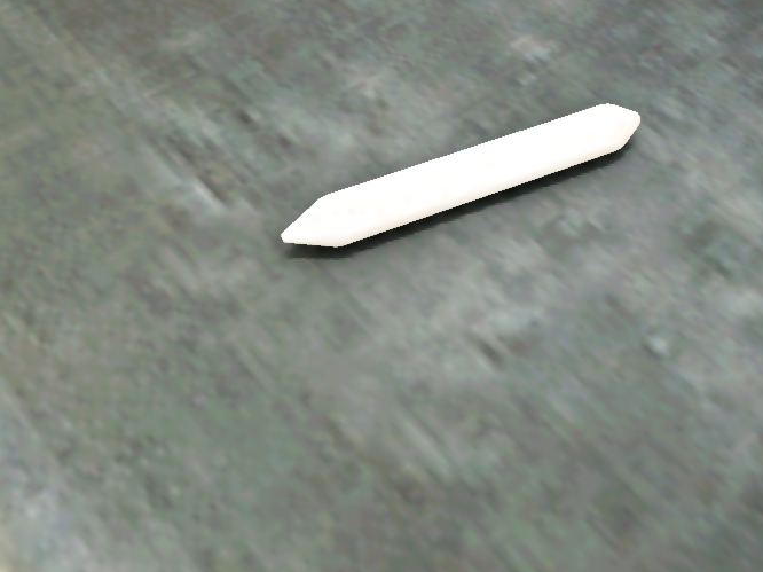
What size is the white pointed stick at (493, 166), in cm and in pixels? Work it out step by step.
True size: about 9.5 cm
Edge pixels: (282, 237), (640, 118)
Size in the image = sqrt((640 - 282)^2 + (237 - 118)^2) = 377 px
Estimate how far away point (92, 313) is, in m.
0.21
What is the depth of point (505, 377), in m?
0.21
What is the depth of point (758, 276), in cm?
23.2
